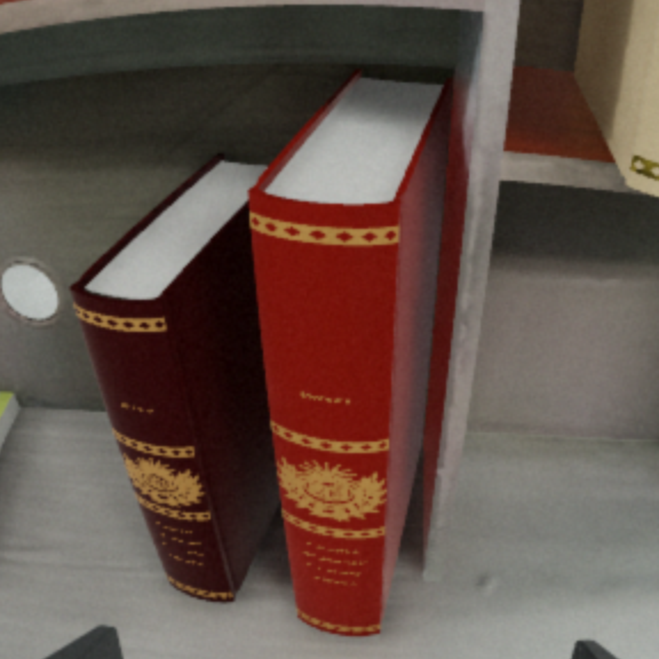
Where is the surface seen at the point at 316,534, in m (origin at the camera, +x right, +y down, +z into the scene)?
(-0.007, 0.099, 0.324)

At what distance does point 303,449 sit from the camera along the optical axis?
0.290 metres

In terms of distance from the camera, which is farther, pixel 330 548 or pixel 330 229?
pixel 330 548

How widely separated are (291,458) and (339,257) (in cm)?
10.8

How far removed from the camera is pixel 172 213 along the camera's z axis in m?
0.339

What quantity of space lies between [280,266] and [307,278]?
0.035 ft

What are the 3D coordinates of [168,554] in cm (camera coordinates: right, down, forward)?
(-9.7, 13.1, 38.3)

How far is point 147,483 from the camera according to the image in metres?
0.342

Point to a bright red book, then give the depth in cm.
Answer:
(326, 250), 22.7 cm

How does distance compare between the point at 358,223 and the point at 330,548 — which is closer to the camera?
the point at 358,223

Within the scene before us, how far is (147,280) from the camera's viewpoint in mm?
289

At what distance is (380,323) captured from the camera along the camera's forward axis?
244 mm

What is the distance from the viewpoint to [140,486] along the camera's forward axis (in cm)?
34.8

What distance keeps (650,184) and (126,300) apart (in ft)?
0.664

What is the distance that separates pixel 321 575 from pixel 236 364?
120 millimetres

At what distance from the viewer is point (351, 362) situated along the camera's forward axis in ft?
0.835

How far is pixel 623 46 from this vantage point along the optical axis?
0.760ft
